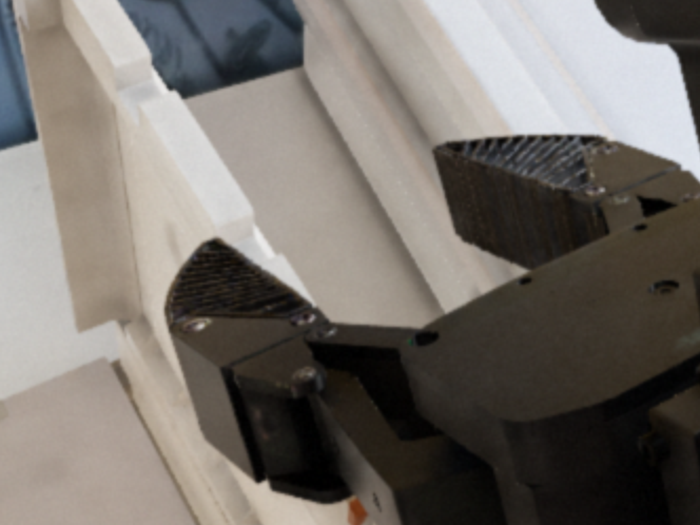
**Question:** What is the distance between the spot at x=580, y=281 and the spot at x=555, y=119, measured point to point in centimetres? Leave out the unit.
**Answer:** 33.3

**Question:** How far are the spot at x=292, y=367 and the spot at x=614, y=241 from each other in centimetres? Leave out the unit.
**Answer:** 6.5

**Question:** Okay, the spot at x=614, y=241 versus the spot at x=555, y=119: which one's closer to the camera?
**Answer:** spot at x=614, y=241

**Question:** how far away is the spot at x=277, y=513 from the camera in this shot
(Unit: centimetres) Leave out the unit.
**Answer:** 54.3

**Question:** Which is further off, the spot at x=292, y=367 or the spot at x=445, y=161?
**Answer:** spot at x=445, y=161

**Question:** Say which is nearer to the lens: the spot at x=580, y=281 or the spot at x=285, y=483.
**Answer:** spot at x=580, y=281

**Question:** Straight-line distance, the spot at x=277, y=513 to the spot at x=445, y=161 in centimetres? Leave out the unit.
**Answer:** 22.0

